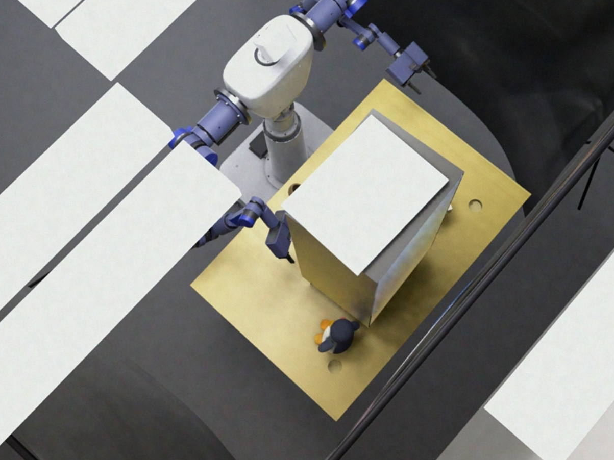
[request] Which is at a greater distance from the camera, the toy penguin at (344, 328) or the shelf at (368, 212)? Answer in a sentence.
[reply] It would be the toy penguin.
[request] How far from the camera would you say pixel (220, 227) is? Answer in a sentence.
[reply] Pixel (220, 227) sits about 8.7 ft away.
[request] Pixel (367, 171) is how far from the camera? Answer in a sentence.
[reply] The depth is 6.7 ft.
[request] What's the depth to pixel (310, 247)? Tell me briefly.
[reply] Roughly 7.2 ft.
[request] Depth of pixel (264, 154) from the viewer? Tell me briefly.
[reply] Roughly 11.7 ft.
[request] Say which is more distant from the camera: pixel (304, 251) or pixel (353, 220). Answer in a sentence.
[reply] Pixel (304, 251) is deeper.
